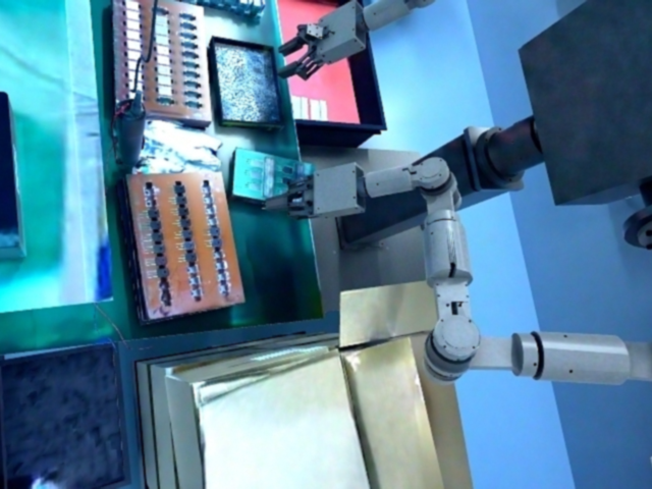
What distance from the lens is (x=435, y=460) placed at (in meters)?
0.812

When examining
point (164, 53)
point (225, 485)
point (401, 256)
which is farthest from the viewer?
point (401, 256)

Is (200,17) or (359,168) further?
(200,17)

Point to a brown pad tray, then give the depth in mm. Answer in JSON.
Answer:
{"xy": [187, 19], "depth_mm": 1004}

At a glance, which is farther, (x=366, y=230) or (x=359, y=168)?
(x=366, y=230)

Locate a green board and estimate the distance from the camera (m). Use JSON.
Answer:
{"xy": [238, 164], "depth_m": 0.996}

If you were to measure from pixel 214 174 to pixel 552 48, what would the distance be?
697mm

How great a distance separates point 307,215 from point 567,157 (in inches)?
19.36

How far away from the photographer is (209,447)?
0.671 metres

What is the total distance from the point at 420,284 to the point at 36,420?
109.0 cm

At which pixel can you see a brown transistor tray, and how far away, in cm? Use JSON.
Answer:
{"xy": [192, 278], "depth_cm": 88.5}

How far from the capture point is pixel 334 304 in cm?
143.3

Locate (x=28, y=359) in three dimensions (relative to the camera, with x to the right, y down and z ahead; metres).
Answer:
(-0.790, 0.304, 1.182)

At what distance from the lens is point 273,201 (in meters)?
0.940

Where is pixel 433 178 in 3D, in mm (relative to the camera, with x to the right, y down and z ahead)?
(187, -114, 767)

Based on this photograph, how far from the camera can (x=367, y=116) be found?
5.267 feet

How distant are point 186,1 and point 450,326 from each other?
37.06 inches

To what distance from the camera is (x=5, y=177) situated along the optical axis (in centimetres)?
52.9

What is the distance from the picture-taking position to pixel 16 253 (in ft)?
1.796

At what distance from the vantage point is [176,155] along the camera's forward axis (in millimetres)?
930

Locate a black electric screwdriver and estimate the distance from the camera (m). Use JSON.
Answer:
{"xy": [129, 125], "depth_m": 0.703}
